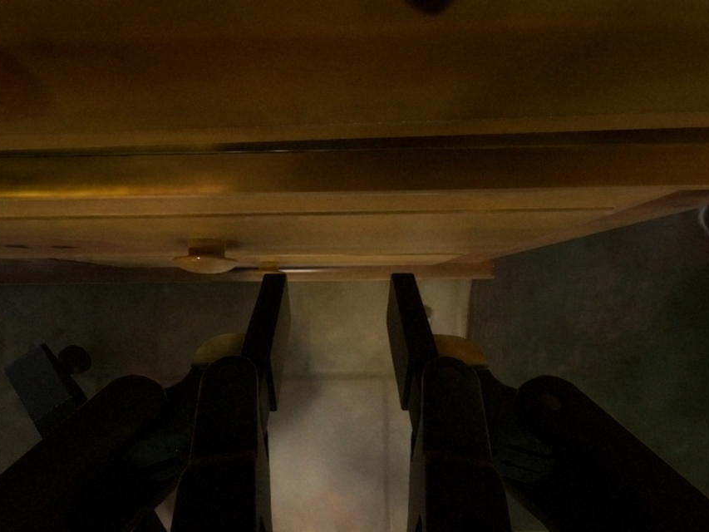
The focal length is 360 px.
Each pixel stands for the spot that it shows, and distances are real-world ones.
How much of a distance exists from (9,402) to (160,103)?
934mm

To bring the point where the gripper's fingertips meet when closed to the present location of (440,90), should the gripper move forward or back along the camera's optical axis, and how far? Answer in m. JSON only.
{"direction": "back", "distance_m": 0.029}

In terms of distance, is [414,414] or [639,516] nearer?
[639,516]

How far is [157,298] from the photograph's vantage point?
717 mm

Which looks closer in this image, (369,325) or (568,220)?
(568,220)

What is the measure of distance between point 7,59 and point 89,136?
46 mm

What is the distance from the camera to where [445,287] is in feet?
2.439

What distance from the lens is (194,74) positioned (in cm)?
8.0

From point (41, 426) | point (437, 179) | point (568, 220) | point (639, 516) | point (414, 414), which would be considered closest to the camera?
point (639, 516)

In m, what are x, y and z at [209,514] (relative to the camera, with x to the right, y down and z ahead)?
(-0.021, 0.035, 0.050)

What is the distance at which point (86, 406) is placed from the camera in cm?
6.7

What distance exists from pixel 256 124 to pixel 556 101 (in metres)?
0.084

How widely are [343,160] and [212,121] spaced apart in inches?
2.32

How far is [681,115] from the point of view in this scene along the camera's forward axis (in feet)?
0.396

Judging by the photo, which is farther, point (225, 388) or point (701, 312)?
point (701, 312)

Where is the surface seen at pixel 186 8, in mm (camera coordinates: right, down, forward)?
(-30, -46, 62)

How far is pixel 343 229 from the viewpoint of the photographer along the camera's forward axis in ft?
0.750

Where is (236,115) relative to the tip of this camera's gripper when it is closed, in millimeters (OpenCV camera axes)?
(-27, -52, -23)

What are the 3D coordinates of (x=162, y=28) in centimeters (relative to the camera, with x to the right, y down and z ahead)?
(-3.7, -4.5, 6.6)

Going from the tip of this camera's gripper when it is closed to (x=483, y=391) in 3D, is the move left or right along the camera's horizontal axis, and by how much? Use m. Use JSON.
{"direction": "right", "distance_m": 0.034}

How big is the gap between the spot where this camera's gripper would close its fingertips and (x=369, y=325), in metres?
0.619

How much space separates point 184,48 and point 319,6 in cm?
3.0

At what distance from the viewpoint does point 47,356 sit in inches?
22.76

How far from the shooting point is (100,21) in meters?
0.064

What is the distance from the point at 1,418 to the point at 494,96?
1013 mm

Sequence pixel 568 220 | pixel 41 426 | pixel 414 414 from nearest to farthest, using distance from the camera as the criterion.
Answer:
1. pixel 414 414
2. pixel 568 220
3. pixel 41 426

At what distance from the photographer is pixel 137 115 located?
0.318 feet
